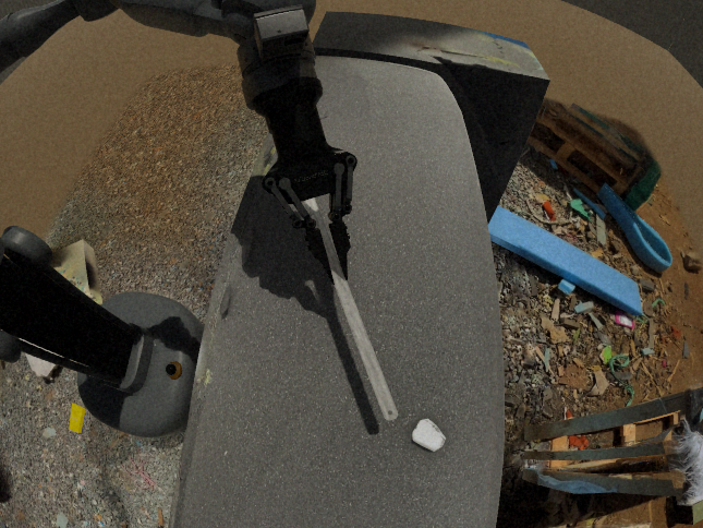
Guess how far the long blue block located at (523, 239) is from the lens. No need to be exact.
Looks like 1.55 metres.
Work out how far the surface at (184, 26) is from the camera's viewpoint. No need to be exact.
0.28 metres, roughly.
Estimate the camera's range to the surface at (264, 35). No need to be exact.
The surface at (264, 35) sits about 0.20 metres away.
For the long flat whitish strip located at (364, 343) and the surface at (144, 400), which is farther from the camera?
That would be the surface at (144, 400).
From the camera's point of view, how much farther is the surface at (588, 272) than the surface at (323, 228)? No need to be exact.
Close to 1.10 metres.
